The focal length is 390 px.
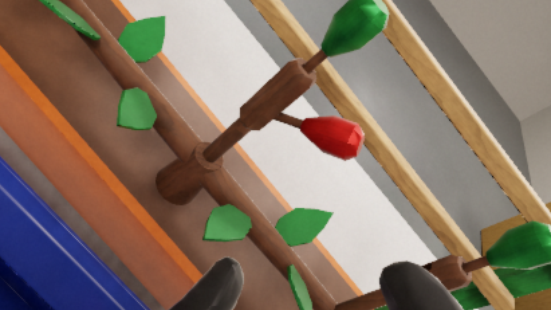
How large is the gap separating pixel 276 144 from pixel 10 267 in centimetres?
22.3

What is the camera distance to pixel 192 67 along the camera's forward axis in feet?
1.119

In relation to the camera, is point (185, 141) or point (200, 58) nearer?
point (185, 141)

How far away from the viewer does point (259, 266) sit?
226mm

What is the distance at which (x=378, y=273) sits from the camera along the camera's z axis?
1.202 feet

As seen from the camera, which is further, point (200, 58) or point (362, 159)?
point (362, 159)

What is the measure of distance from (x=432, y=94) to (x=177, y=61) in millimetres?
228

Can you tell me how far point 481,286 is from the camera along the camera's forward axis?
20.0 centimetres

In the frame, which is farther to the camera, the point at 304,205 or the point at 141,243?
the point at 304,205

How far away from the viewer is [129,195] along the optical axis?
7.82 inches

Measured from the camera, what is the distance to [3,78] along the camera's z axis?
0.643 ft

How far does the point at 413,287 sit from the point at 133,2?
1.083 feet

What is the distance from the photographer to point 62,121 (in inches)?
7.72

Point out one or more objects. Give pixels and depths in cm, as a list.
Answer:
- orange planter box [77,54]: 22.0 cm
- red teardrop-shaped bulb [343,137]: 15.0 cm
- green tapered bulb [522,251]: 13.4 cm

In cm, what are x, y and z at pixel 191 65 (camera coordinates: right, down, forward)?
(-7.1, -7.7, 34.2)

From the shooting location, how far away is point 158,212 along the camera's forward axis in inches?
8.02

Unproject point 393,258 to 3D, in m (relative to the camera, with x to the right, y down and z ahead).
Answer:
(0.123, 0.106, 0.394)

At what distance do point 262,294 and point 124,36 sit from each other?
0.153 m
